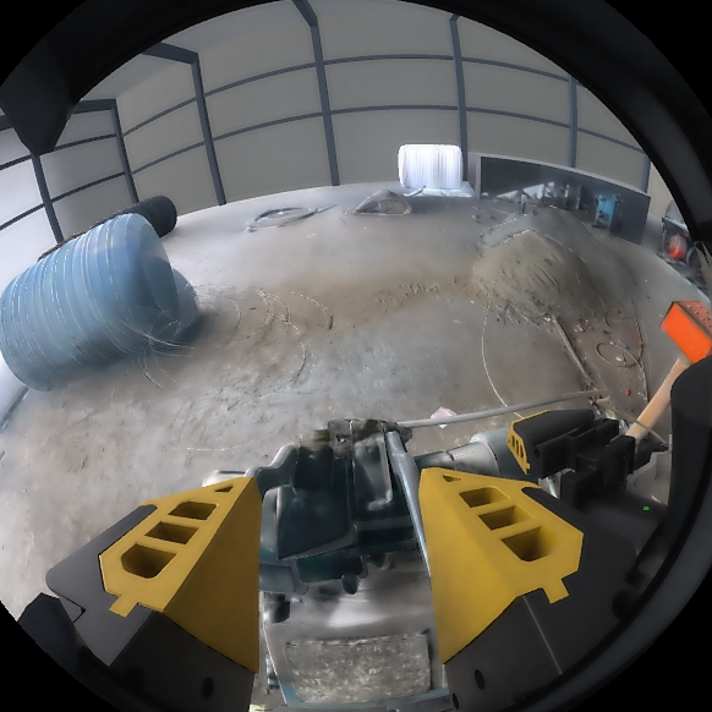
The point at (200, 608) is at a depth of 3.5 cm.
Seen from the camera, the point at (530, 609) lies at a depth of 2.6 cm.
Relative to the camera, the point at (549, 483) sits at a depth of 101.2 cm.
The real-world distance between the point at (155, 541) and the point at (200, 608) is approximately 1.7 cm.
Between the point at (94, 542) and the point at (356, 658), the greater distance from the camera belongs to the point at (356, 658).
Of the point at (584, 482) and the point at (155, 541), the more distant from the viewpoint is the point at (584, 482).
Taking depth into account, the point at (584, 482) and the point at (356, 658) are 25.4 cm apart.
